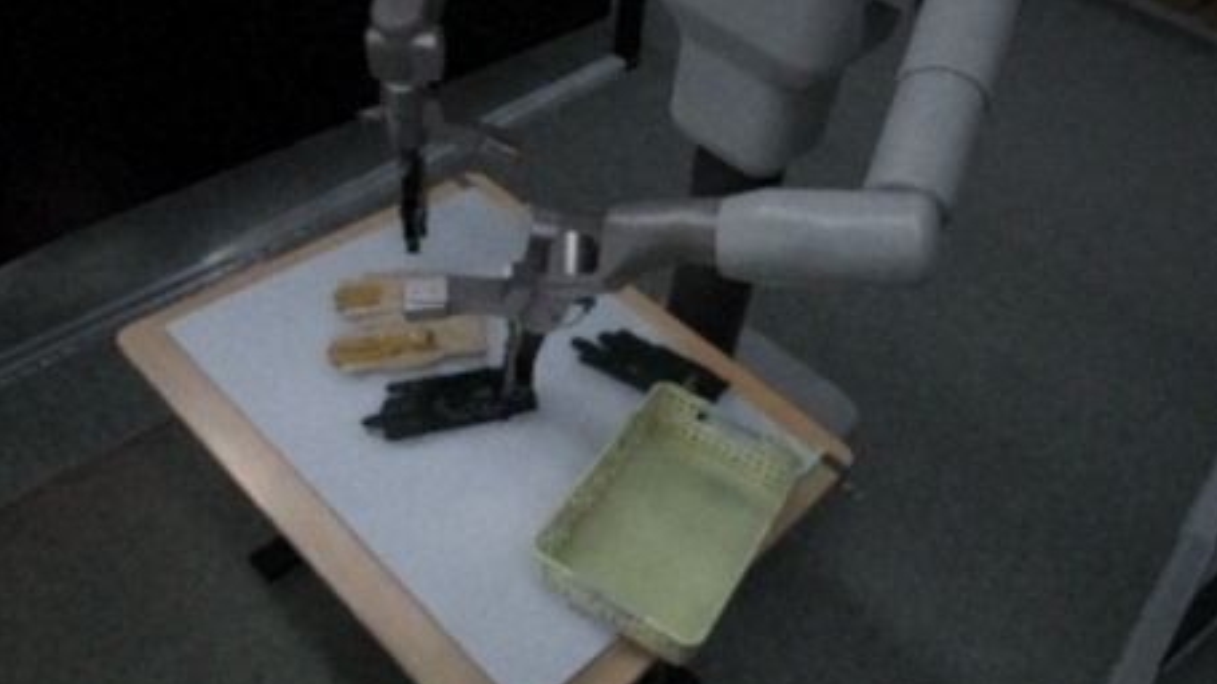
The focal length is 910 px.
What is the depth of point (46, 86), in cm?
167.2
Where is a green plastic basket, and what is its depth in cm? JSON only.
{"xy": [629, 567], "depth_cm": 103.6}
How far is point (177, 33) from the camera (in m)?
1.81
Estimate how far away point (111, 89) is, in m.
1.74
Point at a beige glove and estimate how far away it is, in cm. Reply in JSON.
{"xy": [357, 359], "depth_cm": 117.4}
